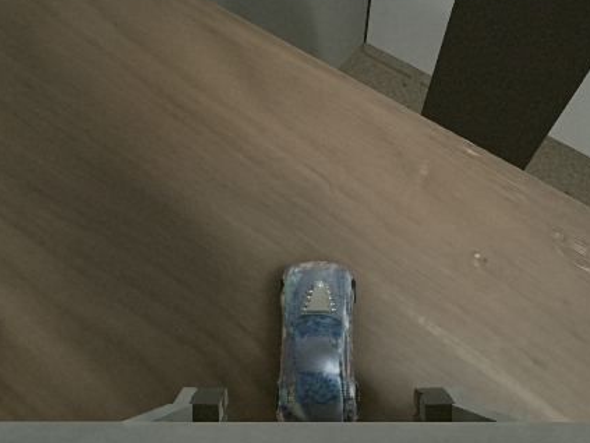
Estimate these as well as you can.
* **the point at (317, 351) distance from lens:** 20.3 centimetres
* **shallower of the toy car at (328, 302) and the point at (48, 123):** The toy car at (328, 302)
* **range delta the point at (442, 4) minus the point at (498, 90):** 73.2 centimetres
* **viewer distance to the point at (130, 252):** 24.9 centimetres
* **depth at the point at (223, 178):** 26.8 centimetres
